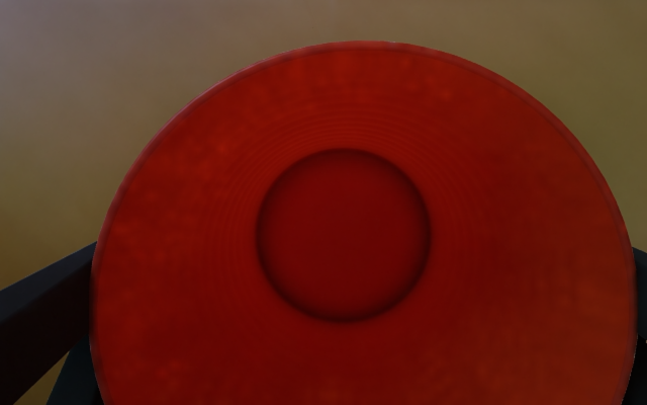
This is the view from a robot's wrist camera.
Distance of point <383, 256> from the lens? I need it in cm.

15 cm

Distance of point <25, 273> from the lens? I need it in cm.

15 cm

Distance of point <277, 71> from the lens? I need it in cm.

7 cm

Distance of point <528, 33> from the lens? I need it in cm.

15 cm

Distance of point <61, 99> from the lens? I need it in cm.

15 cm

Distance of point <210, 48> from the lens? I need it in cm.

15 cm

